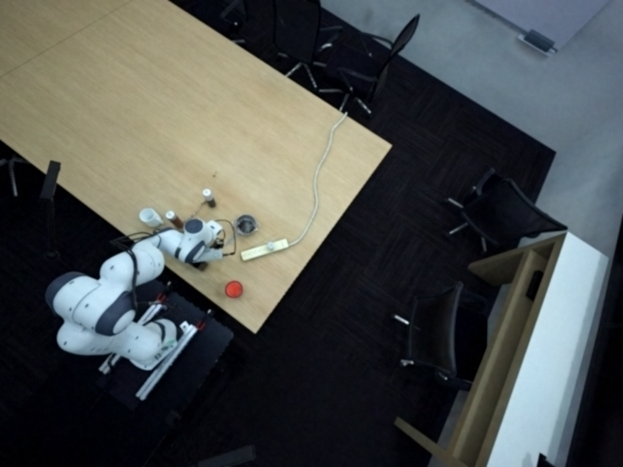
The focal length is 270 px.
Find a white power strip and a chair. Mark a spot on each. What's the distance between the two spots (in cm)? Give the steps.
White power strip: at (259, 250), depth ≈ 153.6 cm
Chair: at (489, 203), depth ≈ 205.2 cm
Gap across the image ≈ 168.4 cm
Depth gap = 205.2 - 153.6 = 51.6 cm
Total distance = √(gap across the image² + depth gap²) = √(168.4² + 51.6²) = 176.1 cm
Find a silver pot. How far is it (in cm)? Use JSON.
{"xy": [248, 218], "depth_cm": 160.0}
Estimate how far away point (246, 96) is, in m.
1.898
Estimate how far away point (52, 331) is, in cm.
193.0
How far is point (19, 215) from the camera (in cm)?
215.2
